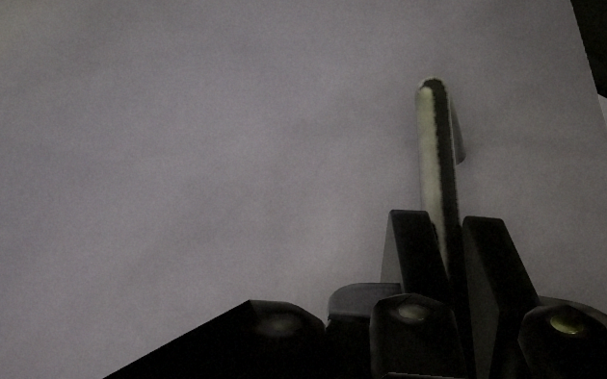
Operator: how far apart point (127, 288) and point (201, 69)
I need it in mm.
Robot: 85mm
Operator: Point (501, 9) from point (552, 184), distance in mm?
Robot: 72mm
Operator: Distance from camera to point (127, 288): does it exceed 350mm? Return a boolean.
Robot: false
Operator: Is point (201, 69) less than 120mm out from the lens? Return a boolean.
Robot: false
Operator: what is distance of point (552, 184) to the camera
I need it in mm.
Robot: 209mm
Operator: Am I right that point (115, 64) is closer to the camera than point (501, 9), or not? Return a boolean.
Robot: false
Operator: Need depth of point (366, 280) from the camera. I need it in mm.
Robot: 205mm
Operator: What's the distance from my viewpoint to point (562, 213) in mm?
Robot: 202mm
